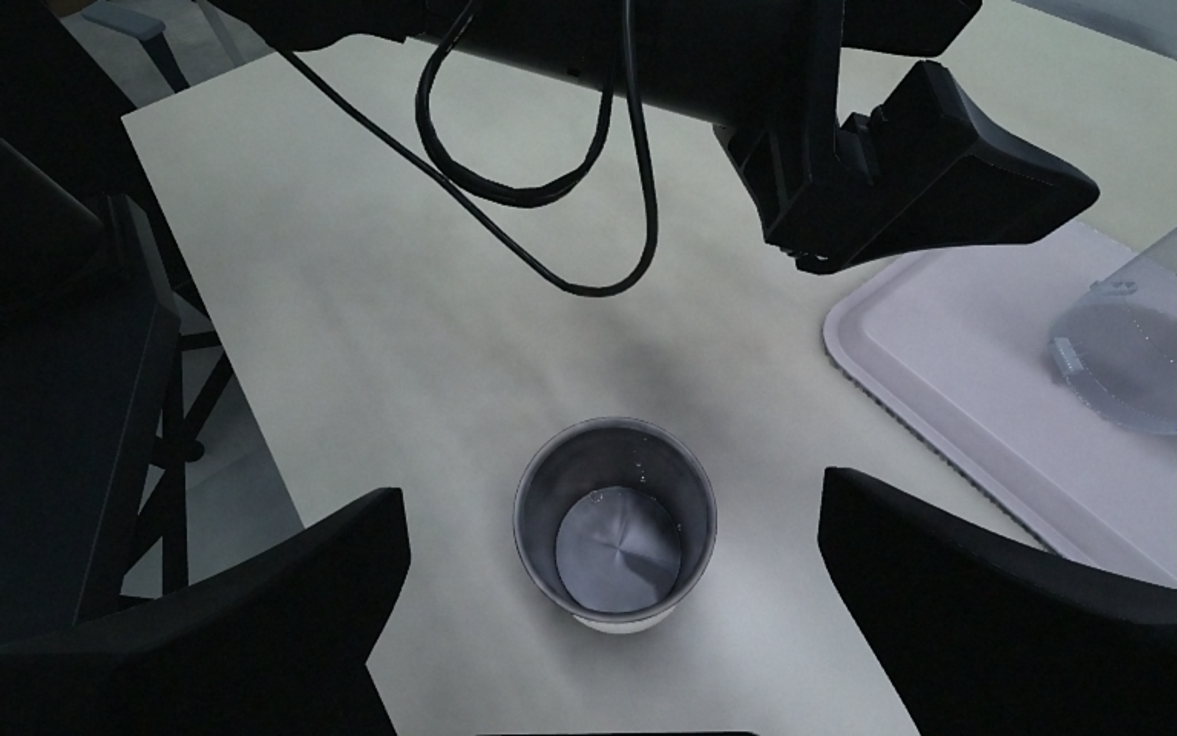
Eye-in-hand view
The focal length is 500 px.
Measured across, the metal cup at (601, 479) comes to 7 cm.
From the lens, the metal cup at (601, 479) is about 24 cm away.
